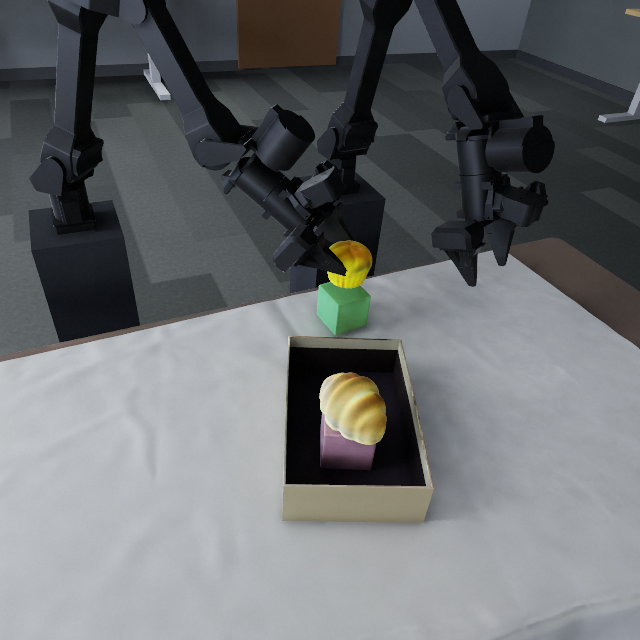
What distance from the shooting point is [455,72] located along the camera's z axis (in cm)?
70.8

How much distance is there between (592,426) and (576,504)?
13.9 centimetres

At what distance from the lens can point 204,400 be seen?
72.3 cm

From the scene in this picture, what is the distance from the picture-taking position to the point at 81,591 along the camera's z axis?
0.523 meters

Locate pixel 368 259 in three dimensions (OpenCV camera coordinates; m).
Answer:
(0.070, -0.088, 0.785)

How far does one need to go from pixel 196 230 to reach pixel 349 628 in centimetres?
224.2

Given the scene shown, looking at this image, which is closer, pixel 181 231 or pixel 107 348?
pixel 107 348

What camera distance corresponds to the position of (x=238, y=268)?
2.325 meters

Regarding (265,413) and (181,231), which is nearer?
(265,413)

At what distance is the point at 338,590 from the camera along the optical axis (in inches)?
21.26

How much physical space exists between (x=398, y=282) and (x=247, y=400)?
0.383 meters

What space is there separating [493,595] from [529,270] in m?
0.654

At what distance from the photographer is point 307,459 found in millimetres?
657

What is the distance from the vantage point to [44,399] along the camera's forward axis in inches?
27.76

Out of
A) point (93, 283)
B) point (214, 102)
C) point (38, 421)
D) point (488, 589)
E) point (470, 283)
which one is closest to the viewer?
point (488, 589)

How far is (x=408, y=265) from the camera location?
2435 mm

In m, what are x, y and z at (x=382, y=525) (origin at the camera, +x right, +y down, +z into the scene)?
(0.069, 0.227, 0.598)
